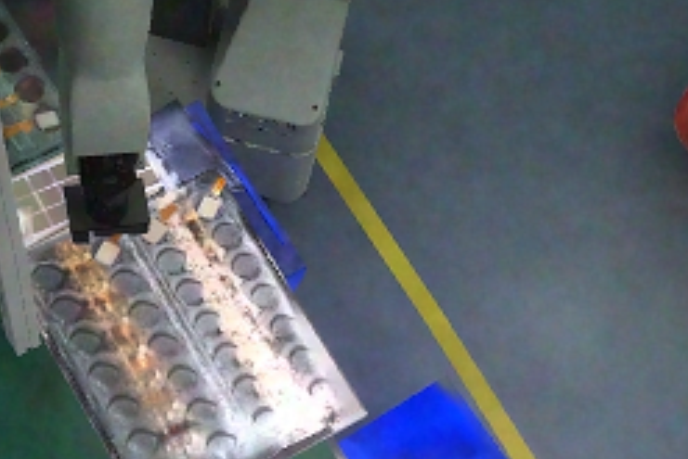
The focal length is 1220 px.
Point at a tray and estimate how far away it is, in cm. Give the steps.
Pixel: (210, 349)
Edge pixels: (78, 400), (286, 281)
Apparent span = sqrt((286 - 78)**2 + (400 - 281)**2) = 240 px
True span ~ 32.7 cm
Distance = focal length * true span / apparent span = 1220 * 32.7 / 240 = 166.2 cm
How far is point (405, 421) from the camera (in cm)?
200.5
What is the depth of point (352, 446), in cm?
197.3
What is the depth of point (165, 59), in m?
2.36
